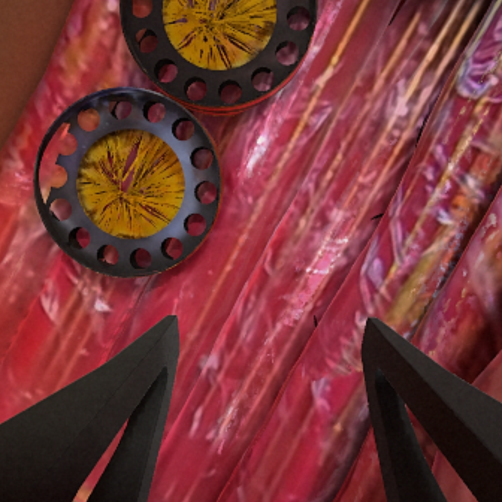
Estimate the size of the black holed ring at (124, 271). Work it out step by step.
Physical size: about 16.9 cm
Edges: (59, 114), (196, 250)
Size in pixels = sqrt((196 - 59)^2 + (250 - 114)^2) = 193 px
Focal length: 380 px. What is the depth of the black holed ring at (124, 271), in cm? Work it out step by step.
Depth = focal length * physical size / size in pixels = 380 * 16.9 / 193 = 33.3 cm
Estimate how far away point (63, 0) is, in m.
0.32
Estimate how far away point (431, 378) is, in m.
0.07
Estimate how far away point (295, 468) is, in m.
0.29
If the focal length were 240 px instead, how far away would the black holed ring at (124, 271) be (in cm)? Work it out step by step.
Depth = focal length * physical size / size in pixels = 240 * 16.9 / 193 = 21.0 cm
